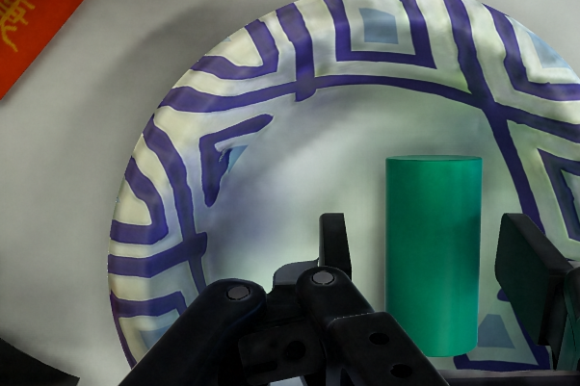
What side-to-side motion aligns the claw with the spot at pixel (322,199)?
left: 2.9 cm

By how much should the gripper move forward to bring its tips level with the spot at pixel (493,302)?
about 1.1 cm

How far do I shift left or right to line up with the spot at pixel (493,302)?
right: 3.1 cm

What's the camera's distance to the spot at pixel (322,199)?
about 18.4 cm

